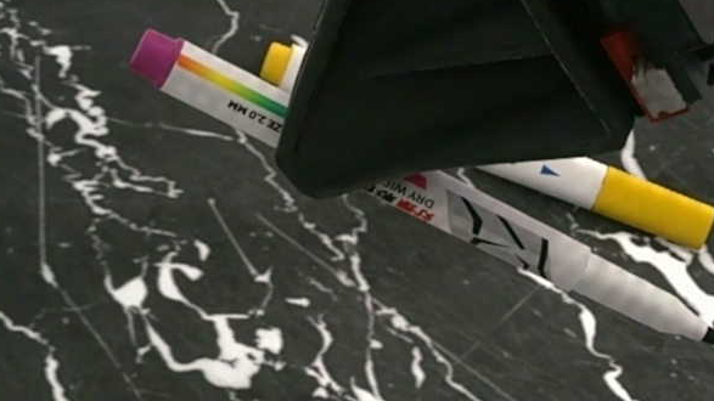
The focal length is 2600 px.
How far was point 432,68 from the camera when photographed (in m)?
0.477

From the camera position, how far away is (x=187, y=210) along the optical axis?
63.6cm

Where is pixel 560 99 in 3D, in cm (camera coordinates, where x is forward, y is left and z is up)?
(48.3, -3.8, 1.9)

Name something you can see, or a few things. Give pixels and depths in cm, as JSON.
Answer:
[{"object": "white pen", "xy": [417, 193], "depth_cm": 51.8}, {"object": "yellow pen cap", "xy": [650, 208], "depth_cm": 66.9}]

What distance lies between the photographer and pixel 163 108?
2.164ft

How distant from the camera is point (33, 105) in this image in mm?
648

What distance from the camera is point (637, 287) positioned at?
0.528 m

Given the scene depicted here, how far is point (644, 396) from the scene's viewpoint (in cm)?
63.1

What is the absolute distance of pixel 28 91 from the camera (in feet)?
2.137

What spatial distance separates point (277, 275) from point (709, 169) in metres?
0.137

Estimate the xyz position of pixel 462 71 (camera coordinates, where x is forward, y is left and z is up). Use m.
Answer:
(0.485, -0.020, 0.024)

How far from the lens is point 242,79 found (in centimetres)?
51.3
